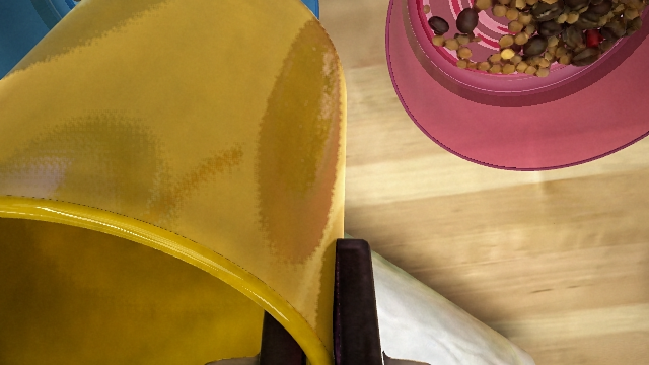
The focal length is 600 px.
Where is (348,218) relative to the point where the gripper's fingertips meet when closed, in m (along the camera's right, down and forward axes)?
(0.014, 0.001, 0.191)

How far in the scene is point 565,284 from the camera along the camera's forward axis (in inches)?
13.60

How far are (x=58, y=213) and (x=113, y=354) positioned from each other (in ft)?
0.28

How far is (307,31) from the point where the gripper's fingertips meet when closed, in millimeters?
61

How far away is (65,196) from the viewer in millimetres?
77

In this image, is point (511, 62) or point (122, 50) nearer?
point (122, 50)

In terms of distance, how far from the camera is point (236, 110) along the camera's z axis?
10.5 cm

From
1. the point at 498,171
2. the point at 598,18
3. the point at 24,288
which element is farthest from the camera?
the point at 498,171

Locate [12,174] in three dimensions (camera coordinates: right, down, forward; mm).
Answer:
(-41, -1, 79)

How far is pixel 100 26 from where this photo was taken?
11.7 centimetres

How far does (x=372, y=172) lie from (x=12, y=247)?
0.600ft

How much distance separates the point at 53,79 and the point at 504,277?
0.29 meters

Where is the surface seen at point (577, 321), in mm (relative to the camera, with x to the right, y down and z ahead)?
(156, 86, 367)

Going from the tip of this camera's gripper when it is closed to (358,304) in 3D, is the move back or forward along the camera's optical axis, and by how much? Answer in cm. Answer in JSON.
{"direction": "back", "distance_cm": 2.0}

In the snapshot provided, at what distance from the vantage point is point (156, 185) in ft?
0.27

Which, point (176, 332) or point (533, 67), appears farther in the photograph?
point (533, 67)

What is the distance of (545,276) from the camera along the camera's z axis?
0.34 metres

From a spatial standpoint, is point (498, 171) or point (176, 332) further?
point (498, 171)

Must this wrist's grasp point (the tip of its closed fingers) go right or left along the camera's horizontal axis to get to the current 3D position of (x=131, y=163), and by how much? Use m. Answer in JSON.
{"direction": "left", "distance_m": 0.026}

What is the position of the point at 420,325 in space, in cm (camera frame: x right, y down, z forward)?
(4.8, 7.2, 29.8)

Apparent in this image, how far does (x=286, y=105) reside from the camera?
4.63 inches

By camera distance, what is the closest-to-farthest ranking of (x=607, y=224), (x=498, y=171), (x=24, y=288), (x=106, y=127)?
(x=106, y=127)
(x=24, y=288)
(x=498, y=171)
(x=607, y=224)

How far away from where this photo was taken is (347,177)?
0.974ft

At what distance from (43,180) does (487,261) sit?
0.948ft

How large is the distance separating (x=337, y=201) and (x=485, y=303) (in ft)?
0.85

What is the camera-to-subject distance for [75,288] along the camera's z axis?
6.08 inches

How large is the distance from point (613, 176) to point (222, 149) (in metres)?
0.26
